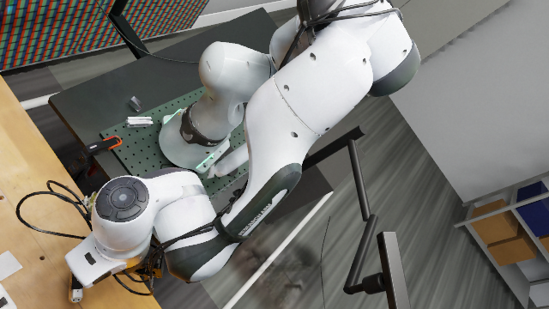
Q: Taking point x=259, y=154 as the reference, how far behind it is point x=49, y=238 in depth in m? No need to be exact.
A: 0.36m
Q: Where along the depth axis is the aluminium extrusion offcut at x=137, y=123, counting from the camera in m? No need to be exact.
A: 1.04m
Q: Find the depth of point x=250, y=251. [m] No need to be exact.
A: 2.15m
